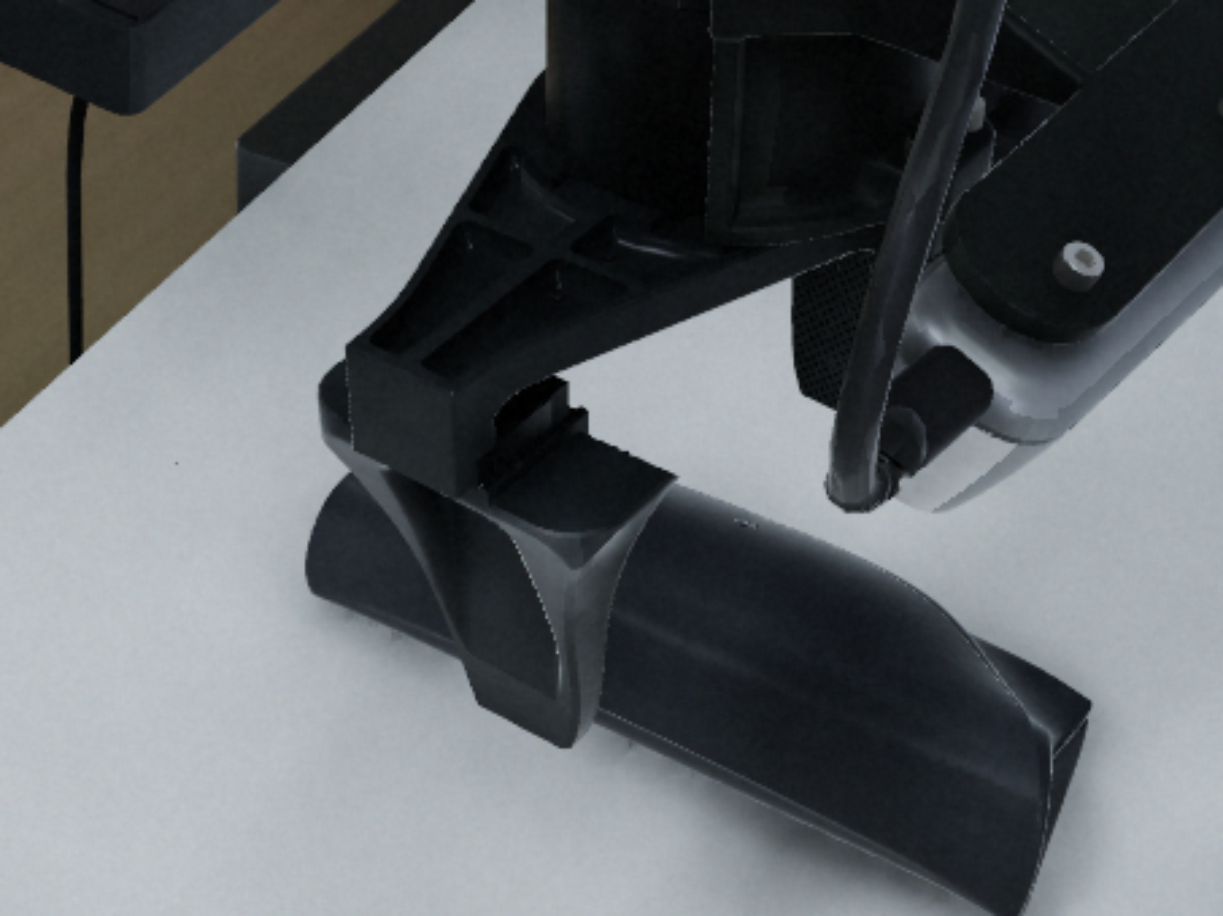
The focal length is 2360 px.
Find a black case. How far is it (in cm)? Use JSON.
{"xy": [811, 736], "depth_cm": 49.7}
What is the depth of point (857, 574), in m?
0.525
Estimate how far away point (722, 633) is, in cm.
50.6
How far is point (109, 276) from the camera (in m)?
1.817
